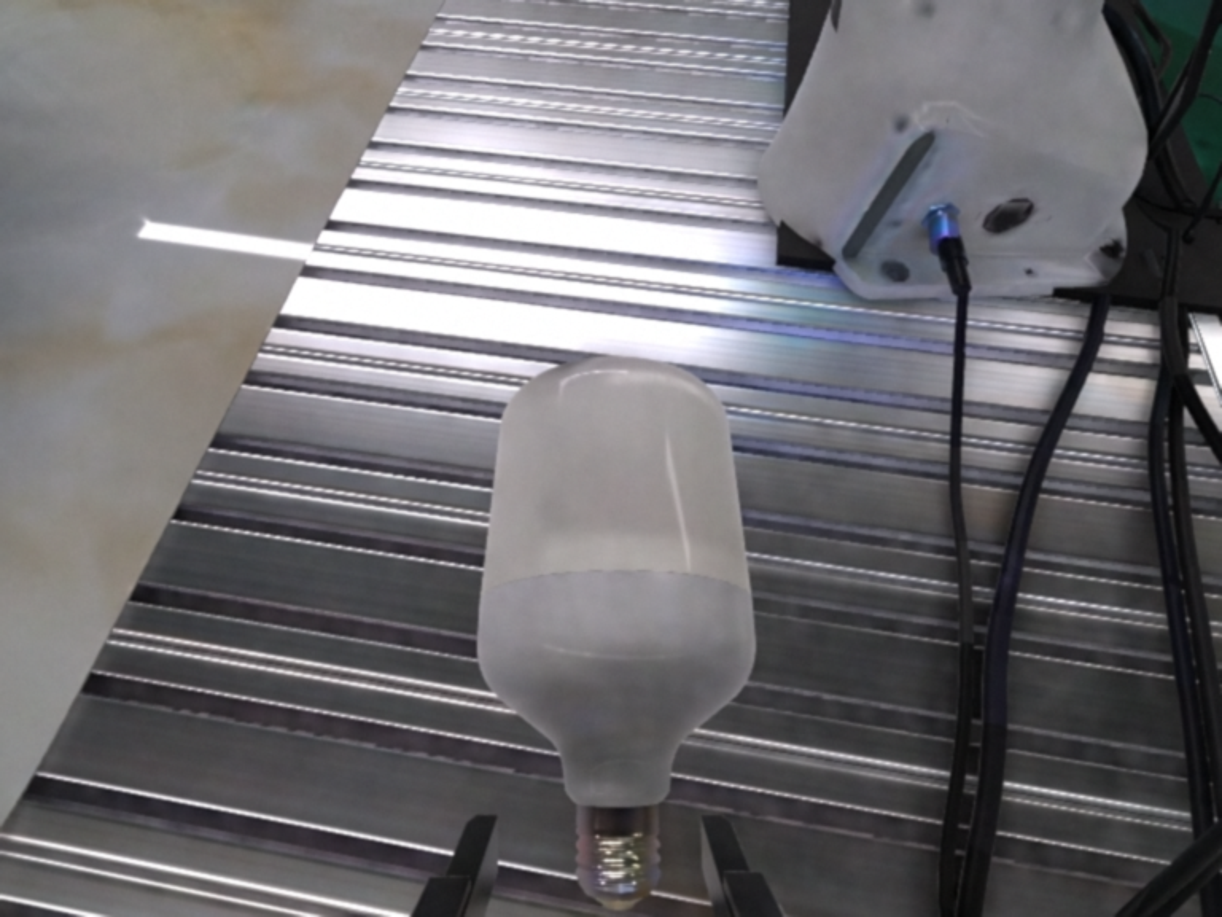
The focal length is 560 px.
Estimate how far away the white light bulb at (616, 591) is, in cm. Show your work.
True size: about 16.8 cm
Edge pixels: (616, 356), (616, 910)
Size in pixels = 910 - 356 = 554 px
Depth = focal length * true size / size in pixels = 560 * 16.8 / 554 = 17.0 cm
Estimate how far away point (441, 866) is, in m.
0.221
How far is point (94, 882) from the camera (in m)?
0.212
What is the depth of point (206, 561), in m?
0.265
